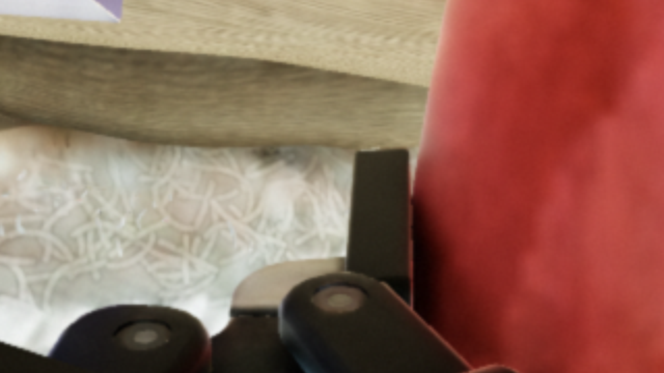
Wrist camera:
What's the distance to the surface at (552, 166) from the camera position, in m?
Estimated at 0.130 meters.

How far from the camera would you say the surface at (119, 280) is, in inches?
That's 16.2 inches.

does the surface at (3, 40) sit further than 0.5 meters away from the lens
no

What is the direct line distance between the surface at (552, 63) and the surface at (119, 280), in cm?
30.1 centimeters or so.

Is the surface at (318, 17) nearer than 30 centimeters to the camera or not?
yes

